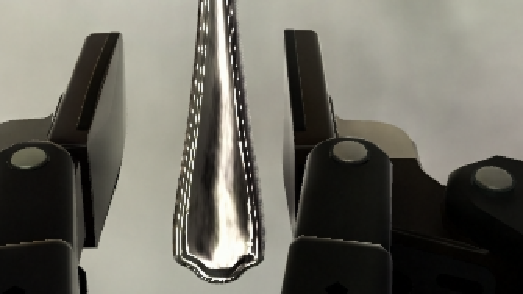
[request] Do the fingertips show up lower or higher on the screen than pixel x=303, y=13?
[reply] Lower
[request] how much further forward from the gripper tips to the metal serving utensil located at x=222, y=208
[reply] Approx. 0.8 cm
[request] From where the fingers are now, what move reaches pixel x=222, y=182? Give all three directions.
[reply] Right by 0.3 cm, then down by 3.3 cm, then forward by 1.1 cm
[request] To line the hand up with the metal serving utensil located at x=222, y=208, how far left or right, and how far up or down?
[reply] Right by 0.3 cm, then down by 3.8 cm
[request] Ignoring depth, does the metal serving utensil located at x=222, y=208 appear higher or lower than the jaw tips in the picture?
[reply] Lower
